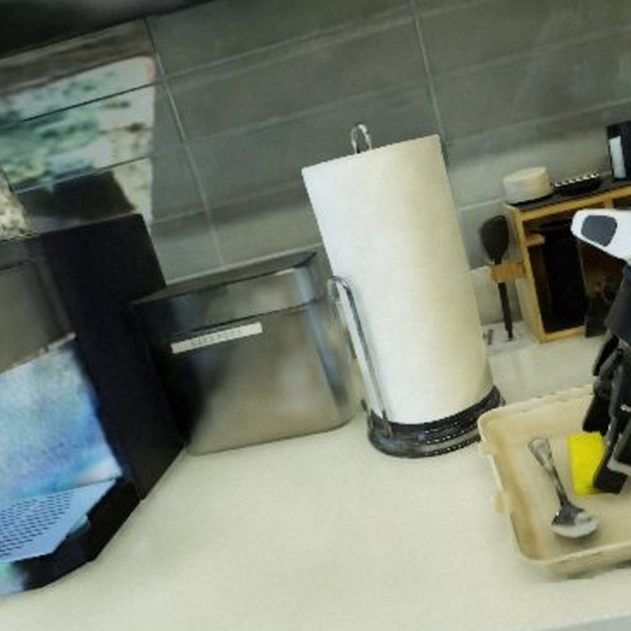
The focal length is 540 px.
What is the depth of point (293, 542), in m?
0.490
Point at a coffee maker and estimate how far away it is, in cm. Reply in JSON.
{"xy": [19, 416], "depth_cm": 60.2}
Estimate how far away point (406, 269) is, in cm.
52.9
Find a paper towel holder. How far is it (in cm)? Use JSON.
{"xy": [392, 430], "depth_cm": 59.1}
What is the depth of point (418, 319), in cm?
54.0
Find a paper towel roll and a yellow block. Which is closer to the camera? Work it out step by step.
Paper towel roll: pixel (418, 238), depth ≈ 52.6 cm
Yellow block: pixel (583, 473), depth ≈ 45.1 cm
Compare the depths: 45.1 < 52.6
Answer: yellow block
